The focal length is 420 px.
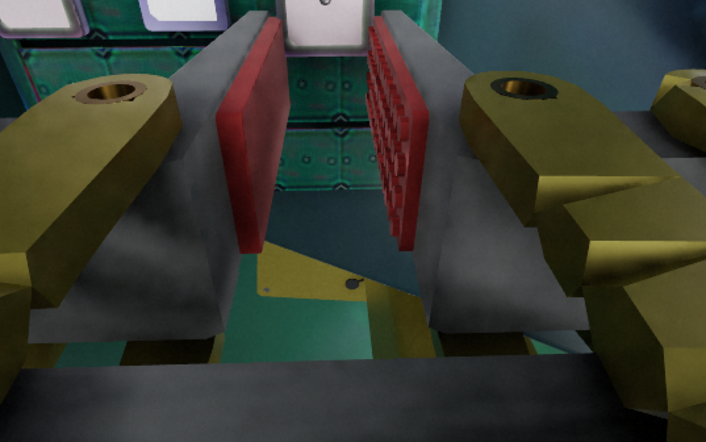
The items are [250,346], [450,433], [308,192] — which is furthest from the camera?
[250,346]

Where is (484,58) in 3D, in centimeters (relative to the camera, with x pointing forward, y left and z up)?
(12.3, -3.8, 4.8)

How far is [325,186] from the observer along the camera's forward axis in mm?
141

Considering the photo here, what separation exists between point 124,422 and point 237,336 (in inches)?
56.48

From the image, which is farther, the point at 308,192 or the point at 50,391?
the point at 308,192

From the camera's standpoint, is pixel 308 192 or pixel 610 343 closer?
pixel 610 343

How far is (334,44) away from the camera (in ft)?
0.307

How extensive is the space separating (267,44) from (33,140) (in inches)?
1.99

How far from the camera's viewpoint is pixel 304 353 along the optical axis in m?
1.431

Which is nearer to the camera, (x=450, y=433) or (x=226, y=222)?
(x=450, y=433)

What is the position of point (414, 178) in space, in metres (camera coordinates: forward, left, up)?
(0.054, -0.008, 0.005)

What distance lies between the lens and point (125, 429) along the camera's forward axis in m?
0.019

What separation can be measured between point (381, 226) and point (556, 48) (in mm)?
80

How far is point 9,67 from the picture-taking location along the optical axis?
113mm

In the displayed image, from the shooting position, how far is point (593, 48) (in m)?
0.123

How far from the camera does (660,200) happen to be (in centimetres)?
2.5

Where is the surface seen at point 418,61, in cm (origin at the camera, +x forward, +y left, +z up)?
(6.2, -1.0, 2.4)

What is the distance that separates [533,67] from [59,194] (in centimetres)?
13.1

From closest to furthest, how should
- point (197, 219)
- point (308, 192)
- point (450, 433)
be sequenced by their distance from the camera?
point (450, 433) < point (197, 219) < point (308, 192)

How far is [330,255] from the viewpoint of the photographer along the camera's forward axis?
166 millimetres

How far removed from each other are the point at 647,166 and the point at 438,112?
23 millimetres

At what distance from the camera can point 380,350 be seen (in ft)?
1.634

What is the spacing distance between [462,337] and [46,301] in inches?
1.70
